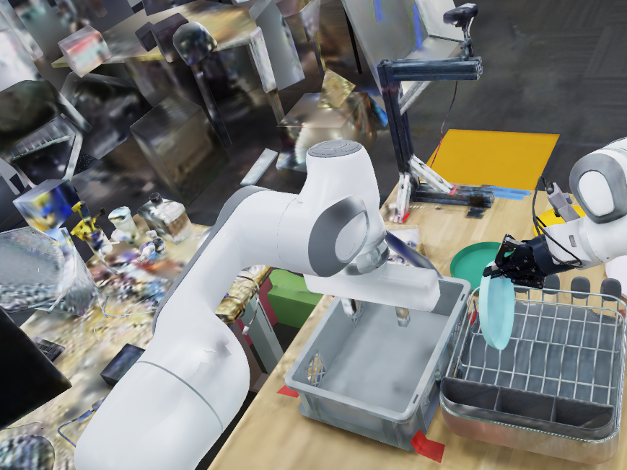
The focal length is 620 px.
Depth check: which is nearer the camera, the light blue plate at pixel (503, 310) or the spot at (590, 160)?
the spot at (590, 160)
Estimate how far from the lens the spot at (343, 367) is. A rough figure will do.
148 cm
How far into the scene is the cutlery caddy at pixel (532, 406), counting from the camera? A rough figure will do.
115 cm
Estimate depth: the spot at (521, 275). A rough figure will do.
118 cm
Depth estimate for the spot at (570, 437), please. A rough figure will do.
108 cm
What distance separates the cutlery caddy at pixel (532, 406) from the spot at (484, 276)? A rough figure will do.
26 cm
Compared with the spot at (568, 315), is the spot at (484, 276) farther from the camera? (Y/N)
N
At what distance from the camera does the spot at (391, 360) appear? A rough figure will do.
146 cm
